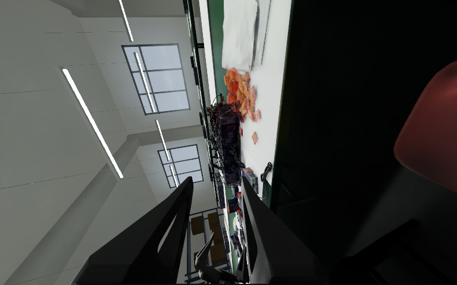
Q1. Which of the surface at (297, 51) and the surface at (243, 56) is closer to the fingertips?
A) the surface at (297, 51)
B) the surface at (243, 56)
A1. A

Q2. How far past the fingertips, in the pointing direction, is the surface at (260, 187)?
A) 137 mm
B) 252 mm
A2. B

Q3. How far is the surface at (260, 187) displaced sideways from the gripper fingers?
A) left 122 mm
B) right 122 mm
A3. B

